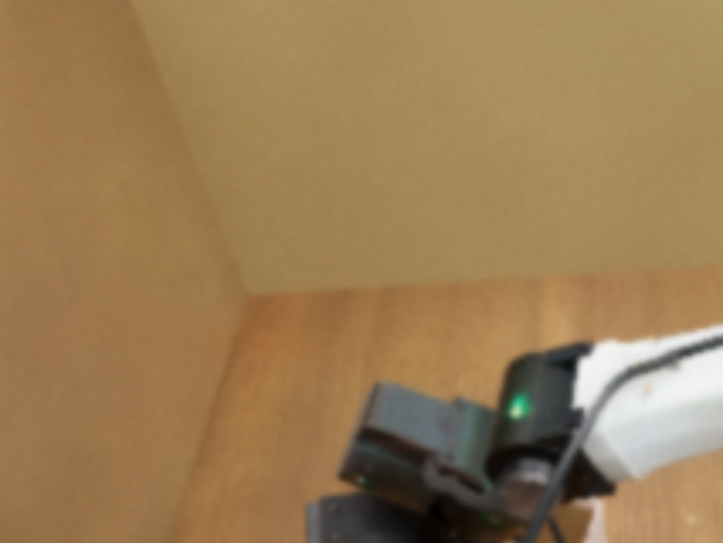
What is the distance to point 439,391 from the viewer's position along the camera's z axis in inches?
42.79

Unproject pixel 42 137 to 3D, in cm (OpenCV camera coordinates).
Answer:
(-26.6, -11.4, 85.7)

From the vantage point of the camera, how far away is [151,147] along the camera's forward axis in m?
1.05

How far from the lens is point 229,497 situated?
105.2 cm

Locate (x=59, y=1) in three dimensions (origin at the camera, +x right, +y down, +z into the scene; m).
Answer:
(-0.267, -0.242, 0.897)

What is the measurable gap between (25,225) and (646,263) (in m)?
0.68

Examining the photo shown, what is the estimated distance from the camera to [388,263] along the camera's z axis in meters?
1.21

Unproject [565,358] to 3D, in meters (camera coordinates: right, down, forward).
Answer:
(0.117, 0.049, 0.563)

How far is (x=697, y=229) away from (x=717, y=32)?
250mm

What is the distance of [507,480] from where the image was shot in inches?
21.44

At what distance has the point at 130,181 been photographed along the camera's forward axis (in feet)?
3.29

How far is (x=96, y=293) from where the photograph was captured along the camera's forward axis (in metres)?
0.93

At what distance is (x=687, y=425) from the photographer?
50.6 centimetres

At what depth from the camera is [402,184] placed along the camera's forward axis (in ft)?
3.69
